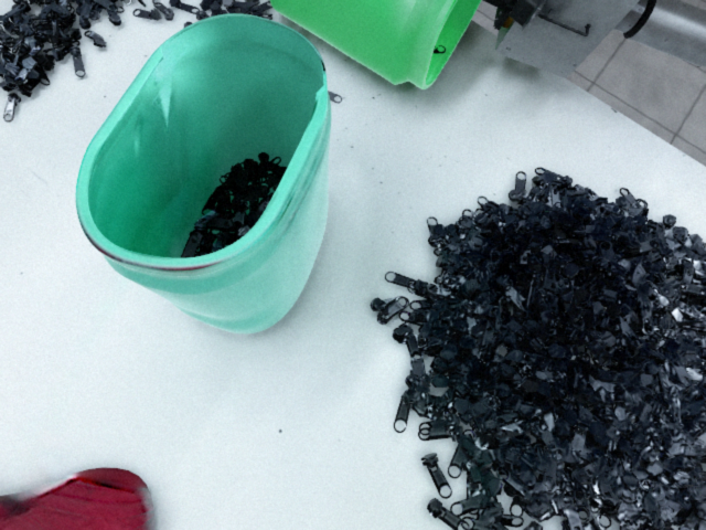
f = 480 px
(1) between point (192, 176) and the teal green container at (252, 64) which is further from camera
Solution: Point (192, 176) is more distant.
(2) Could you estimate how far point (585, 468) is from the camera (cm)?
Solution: Looks like 38.2 centimeters.
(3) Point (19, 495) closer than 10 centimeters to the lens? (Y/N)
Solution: N.
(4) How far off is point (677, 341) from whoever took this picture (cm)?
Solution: Its depth is about 42.8 centimeters.
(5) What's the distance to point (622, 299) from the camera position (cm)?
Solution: I'd estimate 43.3 centimeters.
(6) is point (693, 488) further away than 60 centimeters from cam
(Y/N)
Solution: N.
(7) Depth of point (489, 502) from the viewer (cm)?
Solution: About 38.7 centimeters from the camera.
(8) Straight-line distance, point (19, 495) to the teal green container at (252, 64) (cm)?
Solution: They're about 36.4 centimeters apart.
